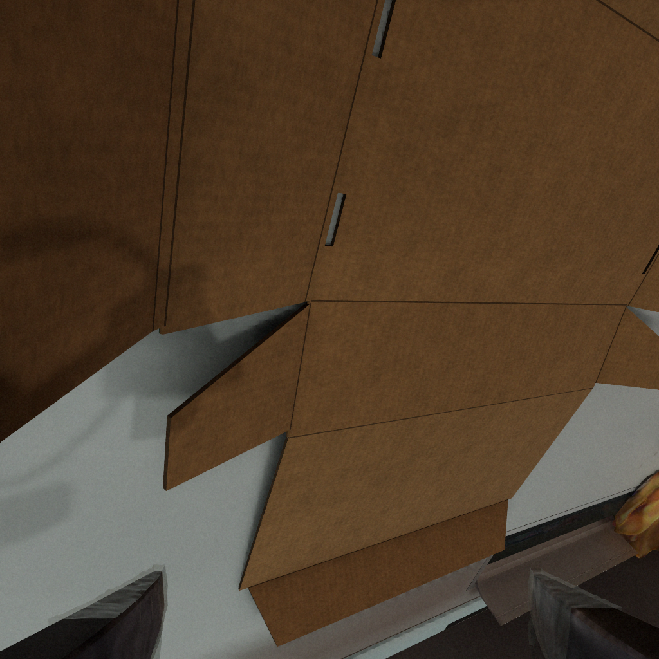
Prompt: Depth to the point at 449,21, please.
Response: In this image, the depth of the point at 449,21 is roughly 182 mm.

Prompt: So how far away from us is the point at 59,621 in this picture?
Response: Looking through the camera, the point at 59,621 is about 75 mm away.

Prompt: How far would I have to move to get from the point at 132,73 to the point at 449,21 in a straight line?
Response: The point at 449,21 lies at a distance from the point at 132,73 of about 140 mm.

Prompt: Checking: how far is the point at 85,339 from my camera right now?
Response: From the lens, the point at 85,339 is about 118 mm away.

Prompt: Estimate the camera's range to the point at 286,259.
Response: The point at 286,259 has a depth from the camera of 194 mm.

